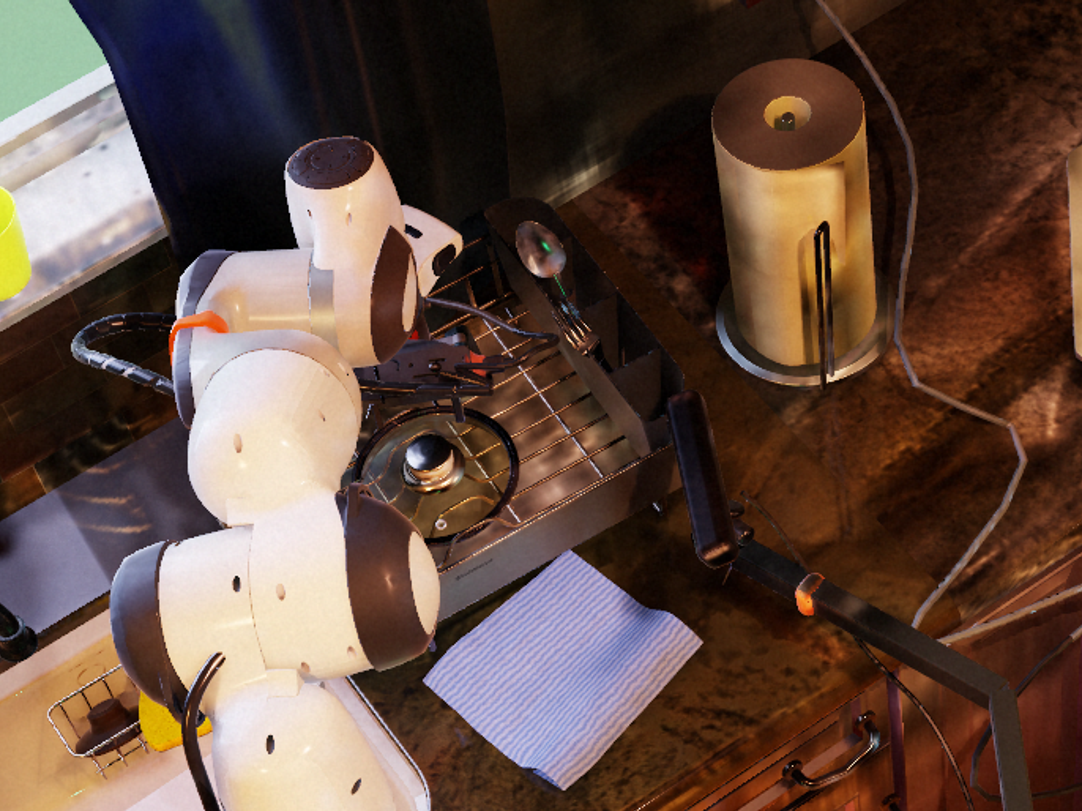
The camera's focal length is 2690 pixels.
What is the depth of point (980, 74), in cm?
275.7
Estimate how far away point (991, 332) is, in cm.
256.1
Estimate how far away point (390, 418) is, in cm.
247.9
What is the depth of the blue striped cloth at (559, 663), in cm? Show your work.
True size: about 18.8 cm
Edges: (490, 741), (625, 591)
Size in pixels = sqrt((625 - 490)^2 + (741 - 591)^2) = 202 px
Depth = focal length * true size / size in pixels = 2690 * 18.8 / 202 = 250.4 cm
